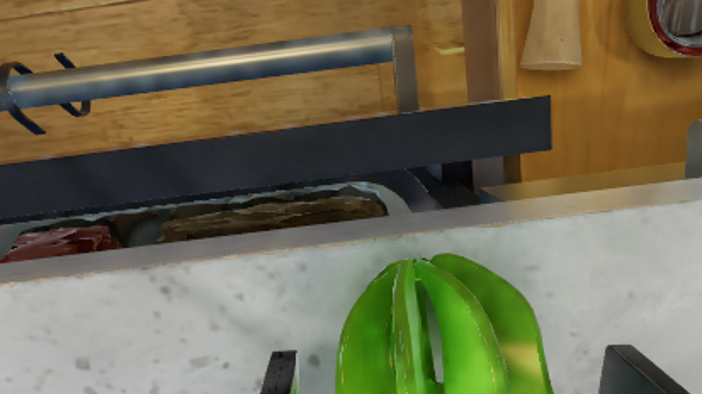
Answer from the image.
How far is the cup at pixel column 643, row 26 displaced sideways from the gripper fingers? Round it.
right by 19 centimetres
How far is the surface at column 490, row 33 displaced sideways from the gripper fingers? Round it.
right by 7 centimetres
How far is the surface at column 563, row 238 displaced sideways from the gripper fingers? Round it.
right by 4 centimetres
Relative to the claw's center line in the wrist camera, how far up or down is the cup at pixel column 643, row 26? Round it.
up by 13 centimetres
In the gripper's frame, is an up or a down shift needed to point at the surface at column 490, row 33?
up
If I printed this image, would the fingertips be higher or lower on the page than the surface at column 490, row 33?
lower
